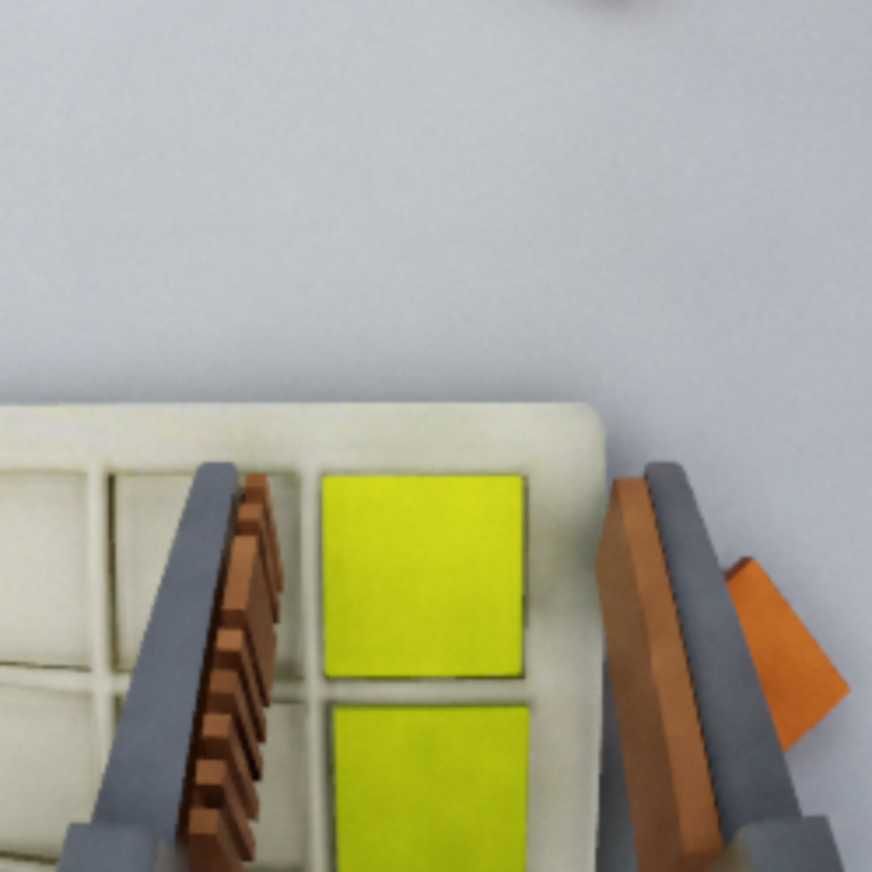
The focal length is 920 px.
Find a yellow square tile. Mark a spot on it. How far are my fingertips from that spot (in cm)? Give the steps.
Where the fingertips would meet: at (440, 524), depth ~ 9.2 cm
Yellow square tile: at (432, 555), depth ~ 11.3 cm
Ahead = object depth - fingertip depth = 11.3 - 9.2 = 2.1 cm
Right of the fingertips ~ 0.0 cm
Down from the fingertips ~ 0.6 cm
Straight-line distance = sqrt(ahead**2 + right**2 + down**2) = sqrt(2.1**2 + 0.0**2 + 0.6**2) = 2.2 cm
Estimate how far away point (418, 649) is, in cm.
11.2
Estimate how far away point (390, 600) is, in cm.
11.2
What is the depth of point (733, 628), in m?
0.07
